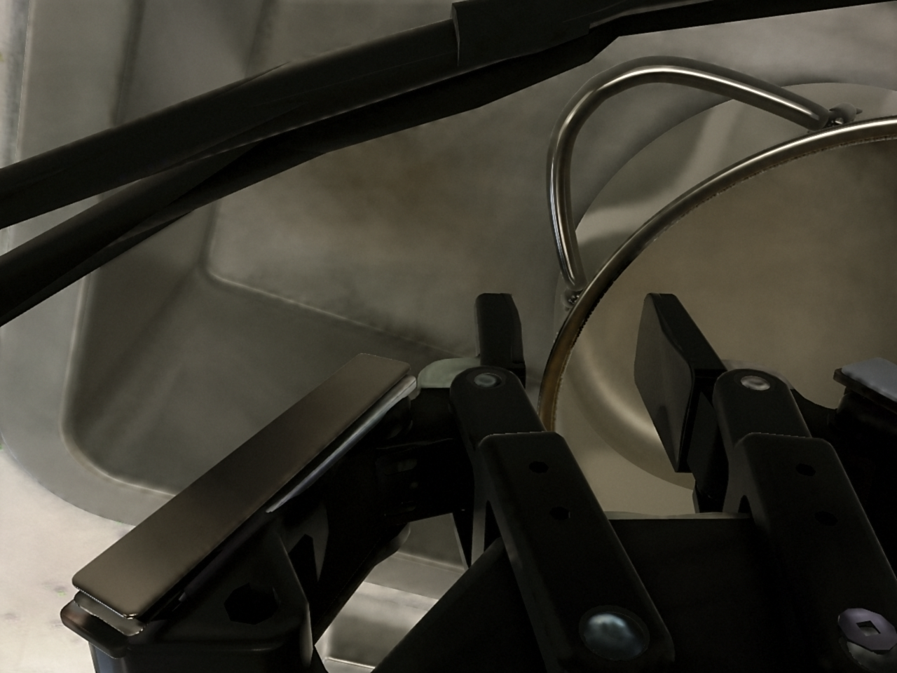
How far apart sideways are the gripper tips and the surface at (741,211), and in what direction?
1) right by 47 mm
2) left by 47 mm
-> 1)
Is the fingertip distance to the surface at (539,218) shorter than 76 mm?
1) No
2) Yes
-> 2)
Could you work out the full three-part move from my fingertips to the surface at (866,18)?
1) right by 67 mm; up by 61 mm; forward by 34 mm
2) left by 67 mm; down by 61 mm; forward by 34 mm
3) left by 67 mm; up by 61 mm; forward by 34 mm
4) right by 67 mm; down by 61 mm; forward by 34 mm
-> 1)
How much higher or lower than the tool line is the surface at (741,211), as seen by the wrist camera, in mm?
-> Up by 14 mm.
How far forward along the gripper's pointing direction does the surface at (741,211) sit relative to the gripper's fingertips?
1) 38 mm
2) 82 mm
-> 1)
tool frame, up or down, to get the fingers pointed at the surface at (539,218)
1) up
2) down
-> 1)
